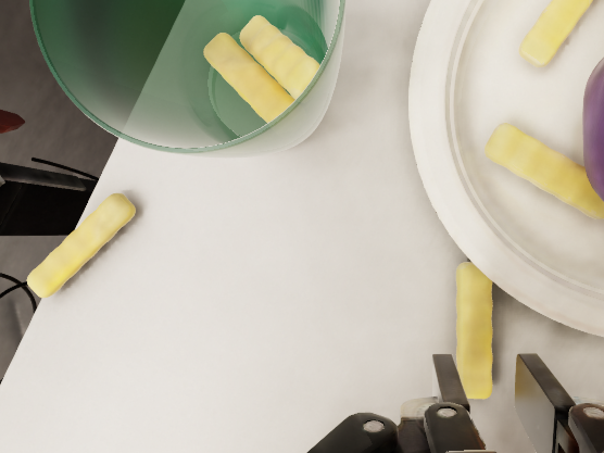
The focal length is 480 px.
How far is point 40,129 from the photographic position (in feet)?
4.012

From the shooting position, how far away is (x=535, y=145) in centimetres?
17.0

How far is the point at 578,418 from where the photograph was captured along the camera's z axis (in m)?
0.104

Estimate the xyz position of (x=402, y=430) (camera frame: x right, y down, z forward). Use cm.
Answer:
(2.6, 5.2, 11.6)

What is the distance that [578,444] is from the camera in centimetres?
10.1

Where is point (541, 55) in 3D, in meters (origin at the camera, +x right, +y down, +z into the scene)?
(0.091, -0.064, 0.171)

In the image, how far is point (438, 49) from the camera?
6.83 inches

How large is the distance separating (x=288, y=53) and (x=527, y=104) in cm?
9.5

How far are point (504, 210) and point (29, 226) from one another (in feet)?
2.244

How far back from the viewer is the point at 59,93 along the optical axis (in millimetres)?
1214

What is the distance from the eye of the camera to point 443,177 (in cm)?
17.1

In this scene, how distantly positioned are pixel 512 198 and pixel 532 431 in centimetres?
8.9

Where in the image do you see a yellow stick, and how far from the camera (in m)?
(85, 238), 0.210 m

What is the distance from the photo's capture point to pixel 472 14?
0.175 meters
